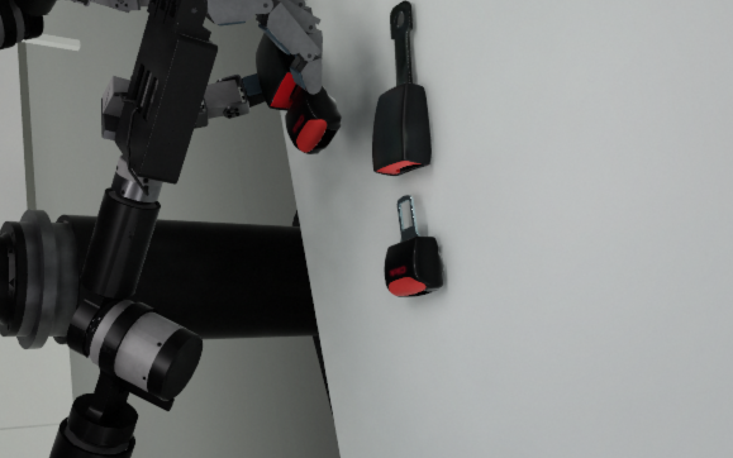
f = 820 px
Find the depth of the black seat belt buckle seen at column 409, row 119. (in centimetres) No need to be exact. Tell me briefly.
Looks like 71 centimeters.
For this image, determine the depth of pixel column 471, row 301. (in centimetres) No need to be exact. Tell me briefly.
The camera is 67 centimeters from pixel column 471, row 301.
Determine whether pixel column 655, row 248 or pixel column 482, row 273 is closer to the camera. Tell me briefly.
Pixel column 655, row 248 is in front.
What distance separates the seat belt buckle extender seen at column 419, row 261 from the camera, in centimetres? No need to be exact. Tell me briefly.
About 69 centimeters.
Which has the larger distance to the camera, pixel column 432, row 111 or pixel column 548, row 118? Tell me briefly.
It would be pixel column 432, row 111.
